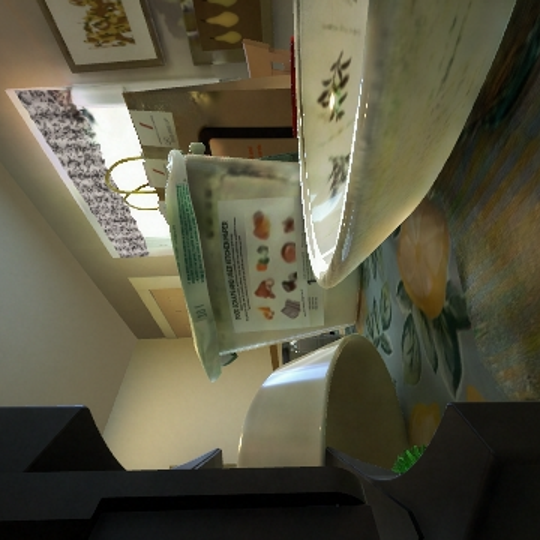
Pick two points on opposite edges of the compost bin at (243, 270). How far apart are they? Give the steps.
Actual span ≈ 24.0 cm
Edges: (216, 156), (292, 340)
Span in pixels = √((292 - 216)² + (340 - 156)²) = 199 px
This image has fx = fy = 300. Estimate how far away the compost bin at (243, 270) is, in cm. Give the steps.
Depth = focal length × actual span / span in pixels = 300 × 24.0 / 199 = 36.2 cm
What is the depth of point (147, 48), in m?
1.388
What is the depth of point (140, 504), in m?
0.032
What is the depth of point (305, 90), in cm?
32.1
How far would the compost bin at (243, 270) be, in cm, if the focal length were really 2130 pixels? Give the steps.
Depth = focal length × actual span / span in pixels = 2130 × 24.0 / 199 = 256.9 cm
